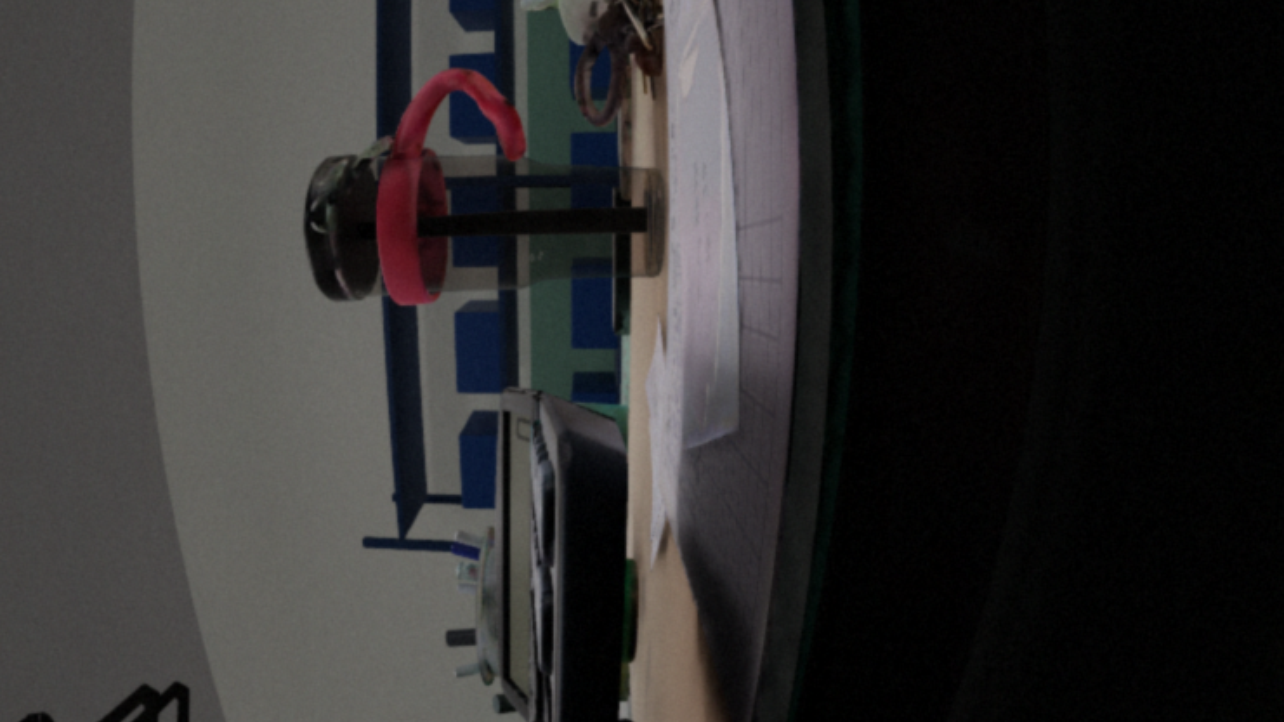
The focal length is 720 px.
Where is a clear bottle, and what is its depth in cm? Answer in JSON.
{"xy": [389, 236], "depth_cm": 37.6}
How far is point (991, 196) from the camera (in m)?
0.114
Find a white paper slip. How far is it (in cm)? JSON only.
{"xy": [700, 70], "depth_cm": 19.3}
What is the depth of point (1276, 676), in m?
0.458
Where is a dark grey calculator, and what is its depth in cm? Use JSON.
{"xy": [571, 571], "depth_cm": 11.6}
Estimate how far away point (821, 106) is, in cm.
10.7
